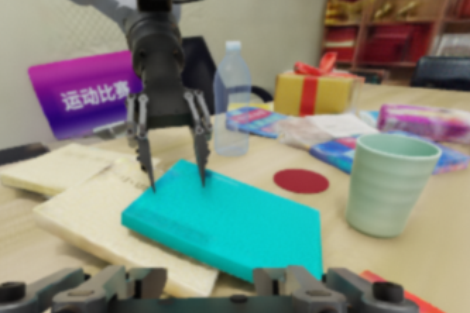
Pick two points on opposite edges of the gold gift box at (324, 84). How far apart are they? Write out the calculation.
Real size ≈ 24.8 cm
Opposite edges: (275, 87), (364, 82)
Size in pixels = √((364 - 275)² + (87 - 82)²) = 89 px
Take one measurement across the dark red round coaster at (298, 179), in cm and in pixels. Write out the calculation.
Real size ≈ 9.1 cm
Opposite edges: (274, 181), (328, 181)
Size in pixels = 328 - 274 = 54 px
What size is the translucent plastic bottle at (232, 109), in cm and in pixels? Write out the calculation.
Real size ≈ 19.8 cm
Opposite edges: (232, 49), (232, 156)
Size in pixels = 156 - 49 = 107 px
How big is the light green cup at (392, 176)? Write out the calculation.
Real size ≈ 12.7 cm
Opposite edges: (382, 239), (400, 135)
Size in pixels = √((400 - 382)² + (239 - 135)²) = 106 px
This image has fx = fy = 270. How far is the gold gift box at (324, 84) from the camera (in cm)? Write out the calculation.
Distance from the camera = focal length · real size / size in pixels = 270 · 24.8 / 89 = 75.2 cm
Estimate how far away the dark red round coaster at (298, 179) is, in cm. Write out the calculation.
Distance from the camera = focal length · real size / size in pixels = 270 · 9.1 / 54 = 45.5 cm
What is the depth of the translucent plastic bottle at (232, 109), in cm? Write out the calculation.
Distance from the camera = focal length · real size / size in pixels = 270 · 19.8 / 107 = 50.0 cm
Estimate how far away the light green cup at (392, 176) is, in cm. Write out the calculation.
Distance from the camera = focal length · real size / size in pixels = 270 · 12.7 / 106 = 32.3 cm
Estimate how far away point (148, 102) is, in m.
0.31
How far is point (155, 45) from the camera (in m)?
0.33
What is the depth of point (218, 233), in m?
0.26
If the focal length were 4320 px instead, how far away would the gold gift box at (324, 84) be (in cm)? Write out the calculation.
Distance from the camera = focal length · real size / size in pixels = 4320 · 24.8 / 89 = 1203.8 cm
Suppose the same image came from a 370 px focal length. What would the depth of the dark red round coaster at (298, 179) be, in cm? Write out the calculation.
Distance from the camera = focal length · real size / size in pixels = 370 · 9.1 / 54 = 62.4 cm
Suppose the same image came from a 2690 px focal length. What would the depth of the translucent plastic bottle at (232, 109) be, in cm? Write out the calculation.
Distance from the camera = focal length · real size / size in pixels = 2690 · 19.8 / 107 = 497.8 cm
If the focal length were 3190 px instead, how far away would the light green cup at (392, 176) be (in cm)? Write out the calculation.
Distance from the camera = focal length · real size / size in pixels = 3190 · 12.7 / 106 = 382.2 cm
